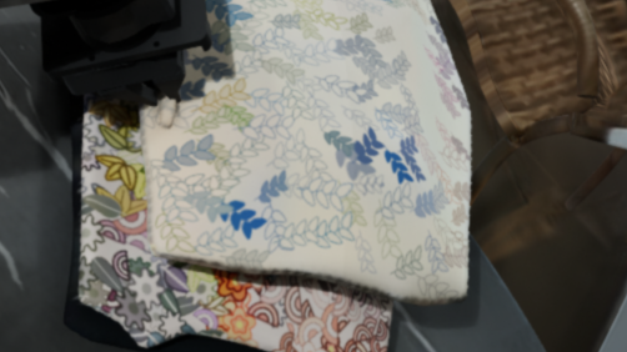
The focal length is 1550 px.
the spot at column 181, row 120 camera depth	101 cm
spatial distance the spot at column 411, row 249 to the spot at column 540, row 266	170 cm
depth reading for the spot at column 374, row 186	103 cm
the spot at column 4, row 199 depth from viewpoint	106 cm
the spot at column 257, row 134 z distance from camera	101 cm
